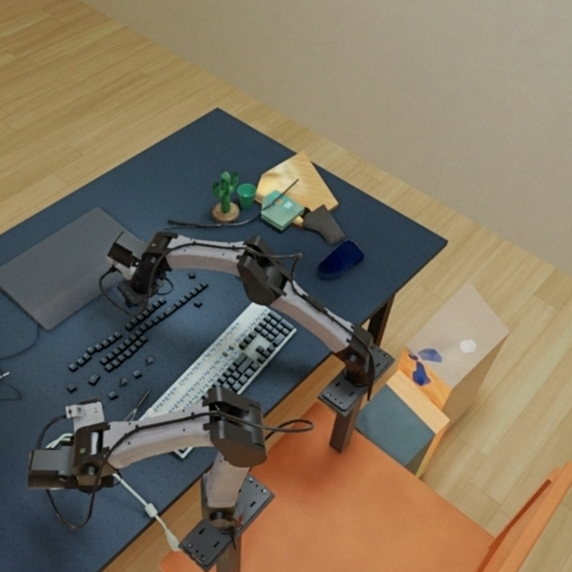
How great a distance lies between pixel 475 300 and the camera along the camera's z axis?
7.306ft

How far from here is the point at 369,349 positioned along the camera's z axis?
5.124ft

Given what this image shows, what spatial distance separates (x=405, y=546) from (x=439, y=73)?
6.217 feet

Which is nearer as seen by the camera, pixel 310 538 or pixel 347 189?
pixel 310 538

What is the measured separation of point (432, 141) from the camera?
3.049 metres

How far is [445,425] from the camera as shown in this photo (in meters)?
2.059

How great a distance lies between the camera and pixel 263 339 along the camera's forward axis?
1685mm

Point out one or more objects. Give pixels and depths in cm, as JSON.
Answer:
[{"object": "grey laptop", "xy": [56, 290], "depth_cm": 175.1}, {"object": "grey pouch", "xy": [324, 221], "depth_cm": 194.8}]

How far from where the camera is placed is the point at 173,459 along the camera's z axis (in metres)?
1.494

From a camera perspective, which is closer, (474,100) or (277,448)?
(277,448)

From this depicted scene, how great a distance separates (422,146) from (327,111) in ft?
1.746

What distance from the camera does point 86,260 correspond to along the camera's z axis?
1819mm

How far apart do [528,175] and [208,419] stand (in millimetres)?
2193

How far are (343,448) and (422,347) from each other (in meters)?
0.417

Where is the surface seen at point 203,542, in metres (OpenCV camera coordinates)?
(-0.165, 0.512, 1.369)

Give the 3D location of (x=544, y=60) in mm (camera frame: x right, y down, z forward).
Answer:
(936, -819, 2503)

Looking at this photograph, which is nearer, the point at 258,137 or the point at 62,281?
the point at 62,281

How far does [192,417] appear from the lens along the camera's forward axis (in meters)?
1.061
